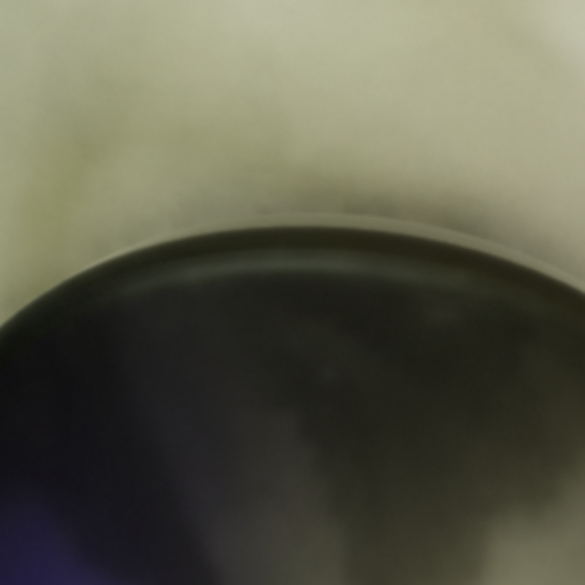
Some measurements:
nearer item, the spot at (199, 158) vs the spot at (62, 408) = the spot at (62, 408)
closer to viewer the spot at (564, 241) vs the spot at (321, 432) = the spot at (321, 432)
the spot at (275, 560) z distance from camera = 84 millimeters
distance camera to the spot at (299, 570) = 84 millimeters
